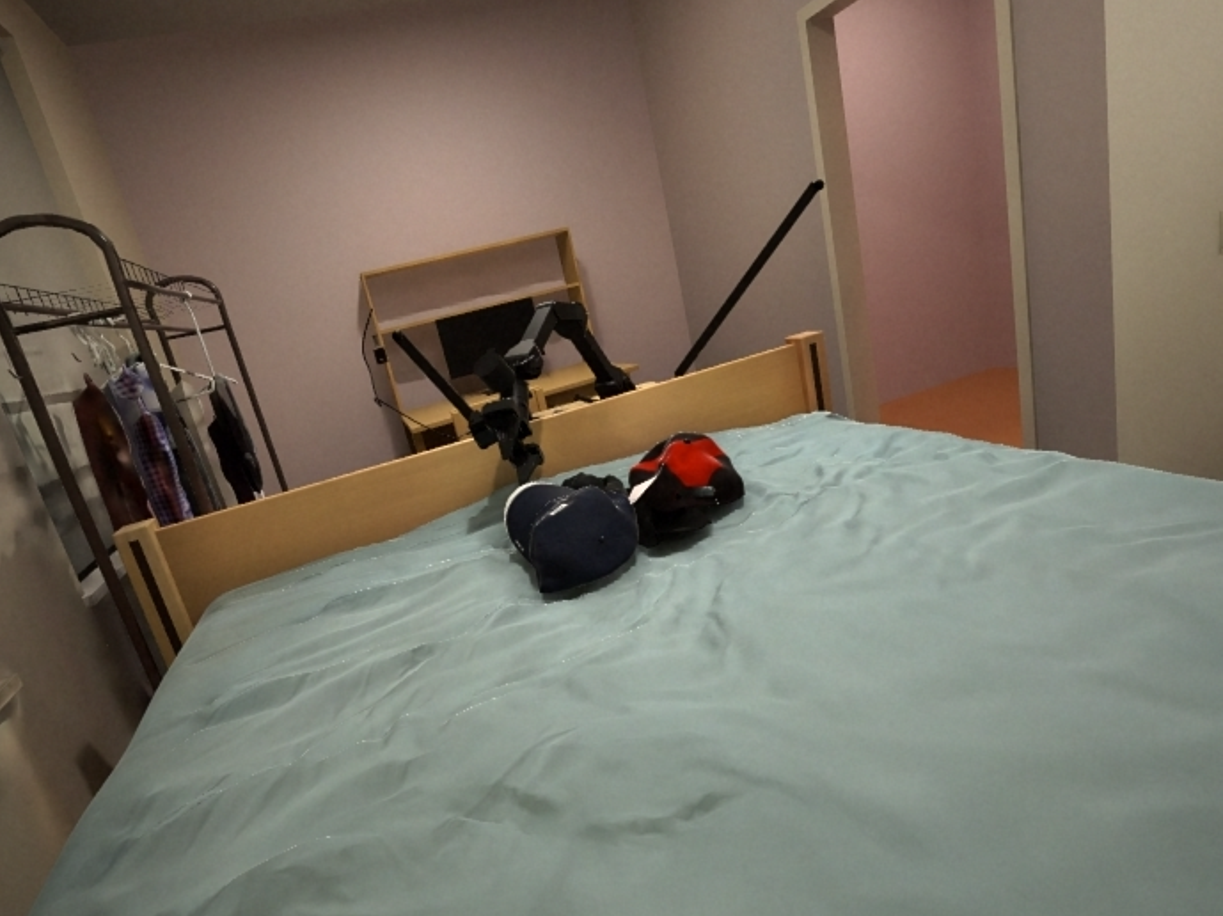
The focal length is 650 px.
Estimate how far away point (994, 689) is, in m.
0.592
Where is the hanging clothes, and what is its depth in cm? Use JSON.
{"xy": [153, 465], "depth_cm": 163.2}
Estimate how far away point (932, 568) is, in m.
0.812
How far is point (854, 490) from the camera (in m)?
1.096
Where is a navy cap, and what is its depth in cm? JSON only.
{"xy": [581, 536], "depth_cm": 100.8}
